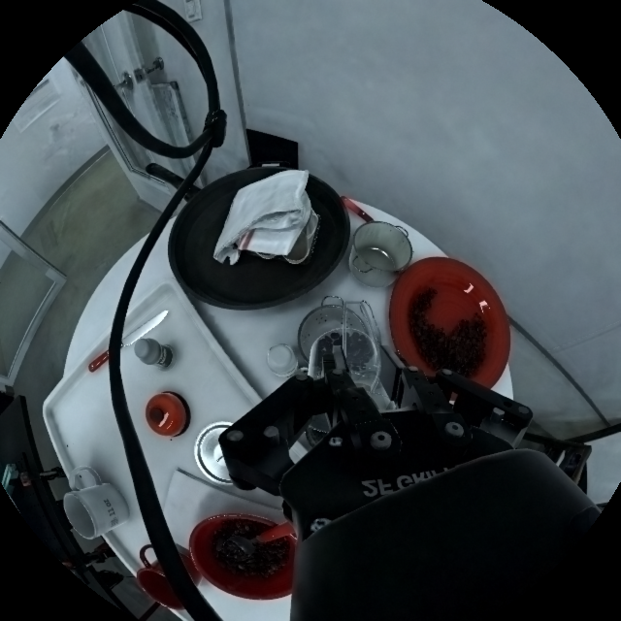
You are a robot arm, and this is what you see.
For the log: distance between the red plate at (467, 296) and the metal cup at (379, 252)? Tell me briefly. roughly 190 millimeters
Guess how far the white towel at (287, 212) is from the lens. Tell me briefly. Looks like 324 millimeters.
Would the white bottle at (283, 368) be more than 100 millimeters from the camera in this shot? yes
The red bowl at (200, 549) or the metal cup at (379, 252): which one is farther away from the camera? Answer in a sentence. The metal cup sits farther back.
